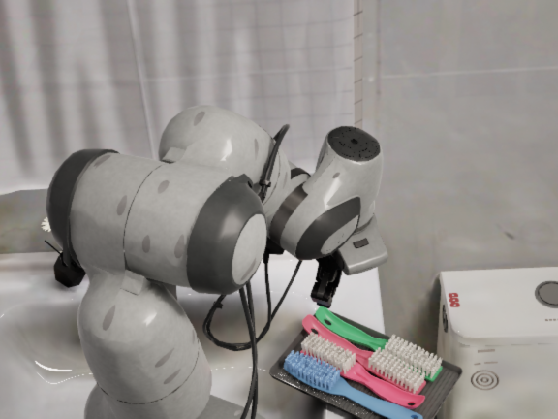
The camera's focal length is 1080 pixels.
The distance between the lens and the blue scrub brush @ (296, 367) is 1.72 metres.
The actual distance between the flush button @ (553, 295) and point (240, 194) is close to 1.10 metres.
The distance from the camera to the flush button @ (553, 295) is 1.93 metres.
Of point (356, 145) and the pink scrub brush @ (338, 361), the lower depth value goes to point (356, 145).
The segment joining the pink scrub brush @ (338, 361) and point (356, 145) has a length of 0.47 metres.
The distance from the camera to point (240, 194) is 0.98 metres.
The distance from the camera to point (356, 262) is 1.45 metres.
